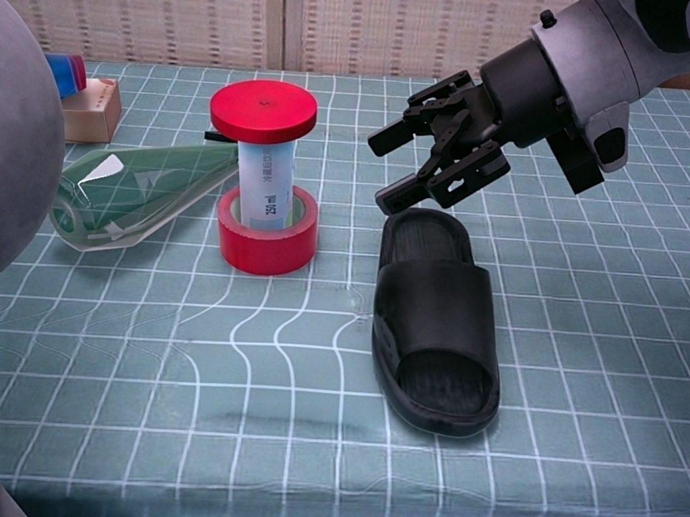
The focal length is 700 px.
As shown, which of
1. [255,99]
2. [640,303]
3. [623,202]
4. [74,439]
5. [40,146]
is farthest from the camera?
[623,202]

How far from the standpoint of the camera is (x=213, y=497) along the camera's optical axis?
1.663 ft

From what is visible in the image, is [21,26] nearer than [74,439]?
Yes

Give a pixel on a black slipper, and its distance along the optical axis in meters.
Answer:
(430, 384), 0.581 meters

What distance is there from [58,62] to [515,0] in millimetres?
639

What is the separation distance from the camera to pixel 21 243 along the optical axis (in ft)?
0.709

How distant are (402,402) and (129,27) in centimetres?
76.5

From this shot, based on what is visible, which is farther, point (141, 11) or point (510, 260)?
point (141, 11)

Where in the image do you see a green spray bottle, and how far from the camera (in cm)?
(134, 183), 65.7 cm

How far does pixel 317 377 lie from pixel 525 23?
2.308 feet

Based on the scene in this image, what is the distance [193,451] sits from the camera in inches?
20.99

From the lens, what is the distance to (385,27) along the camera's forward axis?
1047mm

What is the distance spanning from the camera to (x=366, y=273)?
2.319 feet

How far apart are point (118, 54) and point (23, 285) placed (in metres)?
0.529

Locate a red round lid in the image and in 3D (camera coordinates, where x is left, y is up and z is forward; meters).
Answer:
(240,111), at (0.092, 0.130, 0.617)

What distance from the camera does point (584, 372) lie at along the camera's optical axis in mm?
622

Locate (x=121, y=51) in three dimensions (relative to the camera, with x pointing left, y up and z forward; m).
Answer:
(0.341, 0.316, 1.063)

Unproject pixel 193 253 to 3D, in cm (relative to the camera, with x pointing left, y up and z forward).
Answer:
(15.6, 0.5, 71.4)

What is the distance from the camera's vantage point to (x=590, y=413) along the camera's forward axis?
1.923 ft

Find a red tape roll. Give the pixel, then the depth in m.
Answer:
[278, 258], 0.682 m

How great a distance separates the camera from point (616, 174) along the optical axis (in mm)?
887
